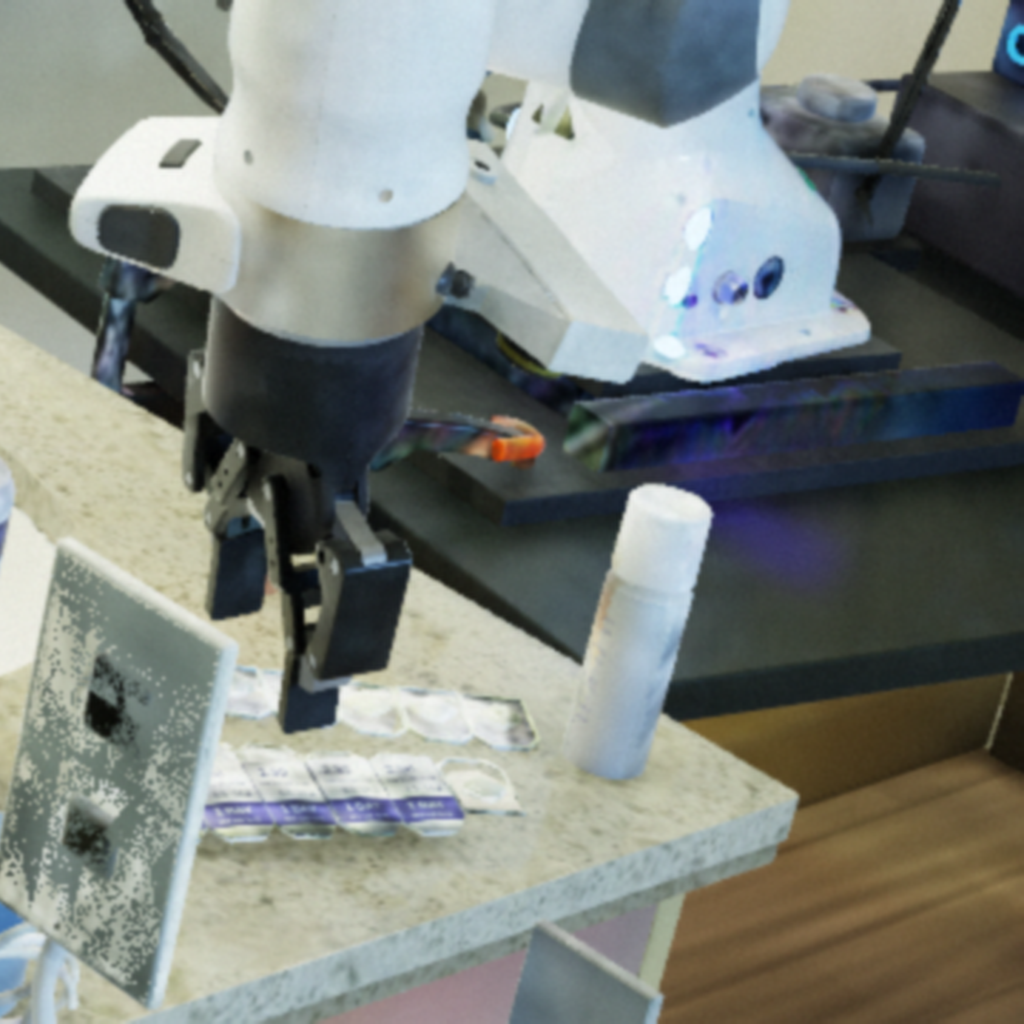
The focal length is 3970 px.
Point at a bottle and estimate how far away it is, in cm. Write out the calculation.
Location: (593, 746)
Endpoints: (583, 666), (665, 688)
Apparent size = √((665 - 583)² + (688 - 666)²) = 85 px
Actual size ≈ 3.4 cm
Distance from the camera = focal length × actual size / apparent size = 3970 × 3.4 / 85 = 158.8 cm
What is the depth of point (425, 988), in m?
1.554
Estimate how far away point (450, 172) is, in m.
1.332
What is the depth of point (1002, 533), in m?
1.959
